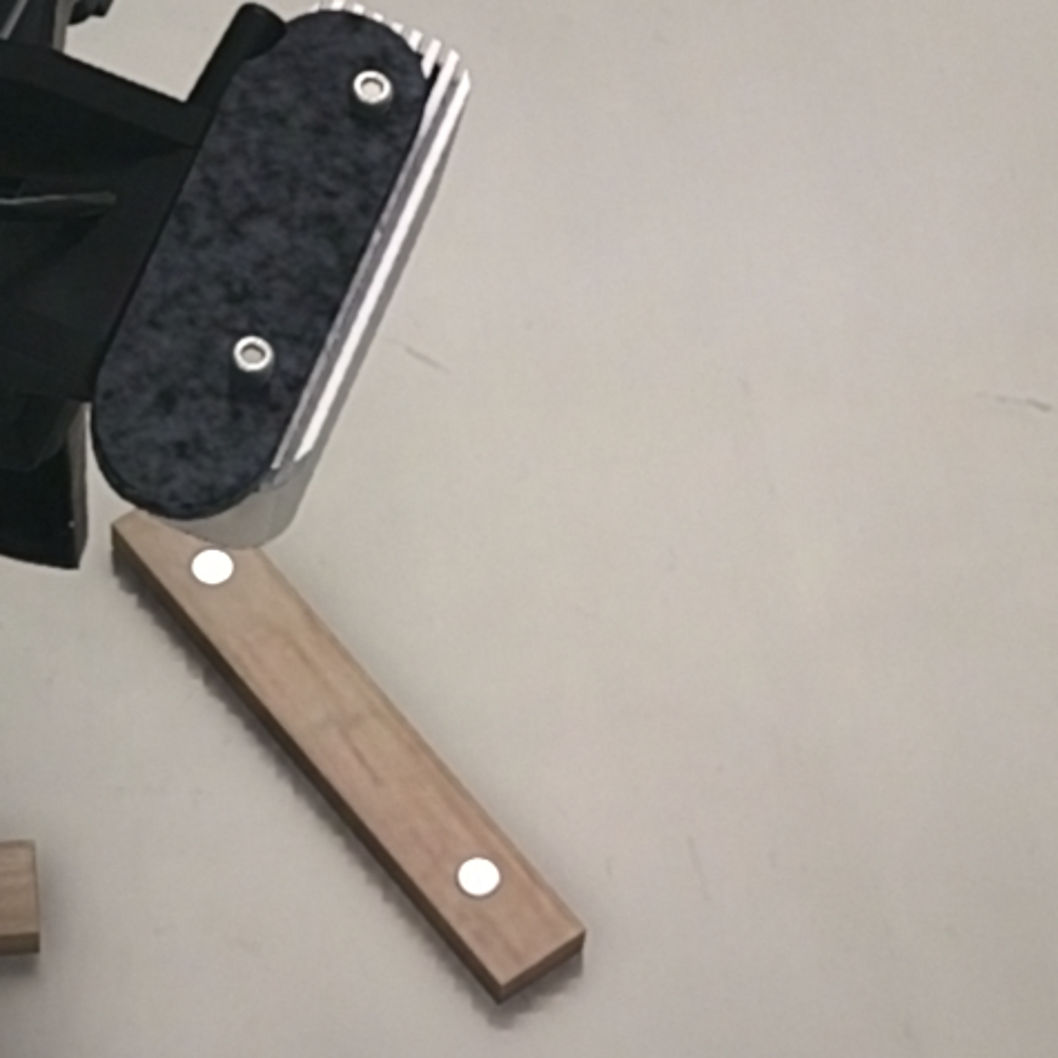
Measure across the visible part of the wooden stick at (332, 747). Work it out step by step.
Real size ≈ 1.9 cm
Edges: (302, 773), (389, 700)
Size in pixels = √((389 − 302)² + (773 − 700)²) = 114 px
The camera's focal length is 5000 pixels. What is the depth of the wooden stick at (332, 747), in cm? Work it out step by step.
Depth = focal length × real size ÷ size in pixels = 5000 × 1.9 ÷ 114 = 83.3 cm
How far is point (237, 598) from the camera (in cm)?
84.5
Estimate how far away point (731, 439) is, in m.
0.876
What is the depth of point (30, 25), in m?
0.740
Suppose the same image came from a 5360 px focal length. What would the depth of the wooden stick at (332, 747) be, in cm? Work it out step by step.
Depth = focal length × real size ÷ size in pixels = 5360 × 1.9 ÷ 114 = 89.3 cm
